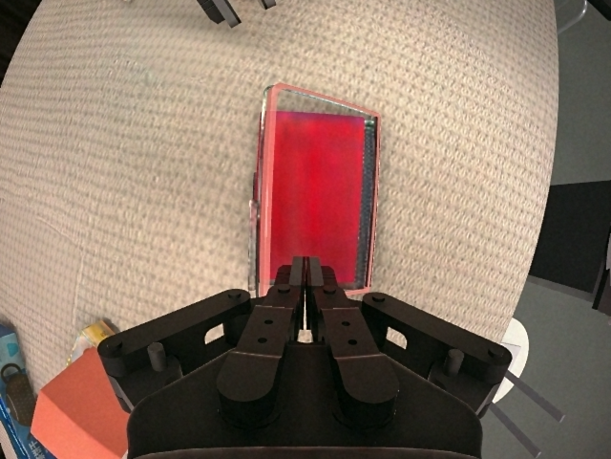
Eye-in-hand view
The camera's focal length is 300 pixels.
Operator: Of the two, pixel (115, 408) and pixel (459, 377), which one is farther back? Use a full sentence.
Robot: Of pixel (115, 408) and pixel (459, 377), the camera is farther from pixel (115, 408).
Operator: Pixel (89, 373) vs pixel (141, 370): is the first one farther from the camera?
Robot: yep
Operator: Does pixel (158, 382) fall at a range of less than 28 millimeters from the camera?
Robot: nope
